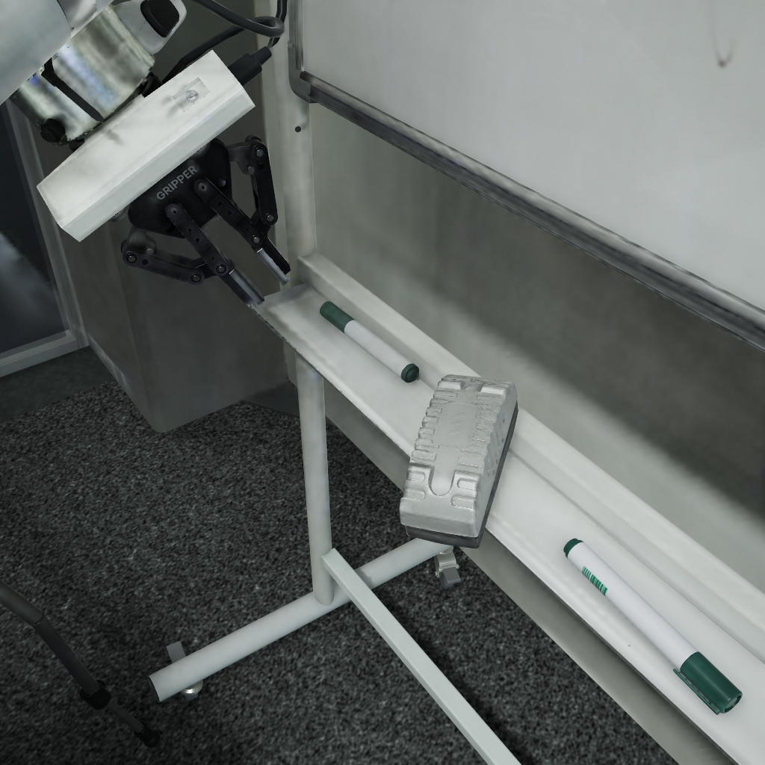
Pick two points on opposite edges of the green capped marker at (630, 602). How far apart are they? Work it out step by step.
Real size ≈ 10.8 cm
Edges: (568, 540), (686, 658)
Size in pixels = √((686 − 568)² + (658 − 540)²) = 167 px
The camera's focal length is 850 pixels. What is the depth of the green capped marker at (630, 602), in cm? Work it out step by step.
Distance from the camera = focal length × real size ÷ size in pixels = 850 × 10.8 ÷ 167 = 55.0 cm
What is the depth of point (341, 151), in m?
1.310
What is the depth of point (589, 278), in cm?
96.5
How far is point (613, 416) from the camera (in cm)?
101.9
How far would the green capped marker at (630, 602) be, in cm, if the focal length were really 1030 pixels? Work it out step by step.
Distance from the camera = focal length × real size ÷ size in pixels = 1030 × 10.8 ÷ 167 = 66.6 cm
